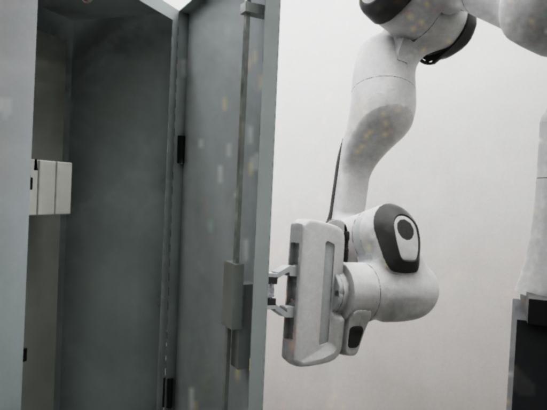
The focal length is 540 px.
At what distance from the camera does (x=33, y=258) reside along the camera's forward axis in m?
0.914

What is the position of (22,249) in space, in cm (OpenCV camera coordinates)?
(-28.1, 4.9, 60.1)

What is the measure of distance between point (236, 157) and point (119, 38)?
1.316 ft

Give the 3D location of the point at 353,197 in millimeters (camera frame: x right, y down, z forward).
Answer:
(140, -13, 933)

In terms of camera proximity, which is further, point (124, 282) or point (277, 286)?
point (277, 286)

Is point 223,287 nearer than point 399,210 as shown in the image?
Yes

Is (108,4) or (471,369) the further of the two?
(471,369)

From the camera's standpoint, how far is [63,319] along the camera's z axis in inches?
40.02

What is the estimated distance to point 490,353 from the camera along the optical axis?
1062mm

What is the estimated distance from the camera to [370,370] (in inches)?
45.15

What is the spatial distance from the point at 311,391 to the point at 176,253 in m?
0.496

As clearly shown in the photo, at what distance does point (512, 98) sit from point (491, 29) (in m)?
0.143

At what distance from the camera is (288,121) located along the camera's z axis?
3.962 ft

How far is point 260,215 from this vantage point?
633 millimetres

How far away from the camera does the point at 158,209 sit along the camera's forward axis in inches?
36.99

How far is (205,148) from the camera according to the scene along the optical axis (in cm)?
83.6

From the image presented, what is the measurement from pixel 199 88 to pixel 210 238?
0.247 meters
